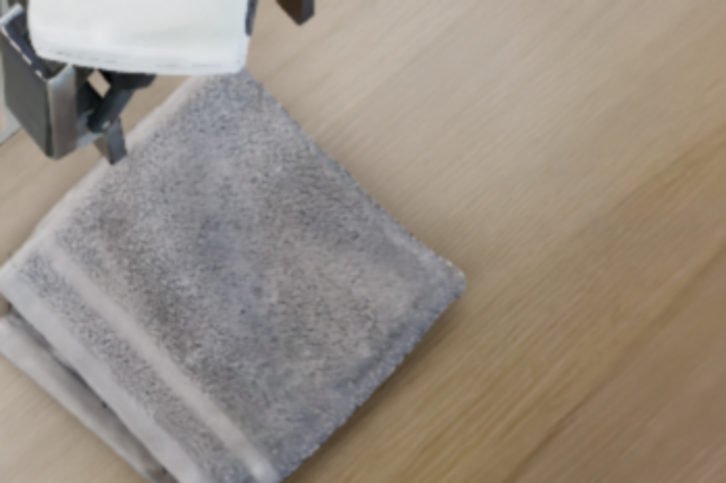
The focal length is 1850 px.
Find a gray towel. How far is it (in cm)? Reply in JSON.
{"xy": [217, 359], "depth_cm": 87.0}
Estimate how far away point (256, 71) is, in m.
0.942
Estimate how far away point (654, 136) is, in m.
0.927
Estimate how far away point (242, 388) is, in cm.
86.6
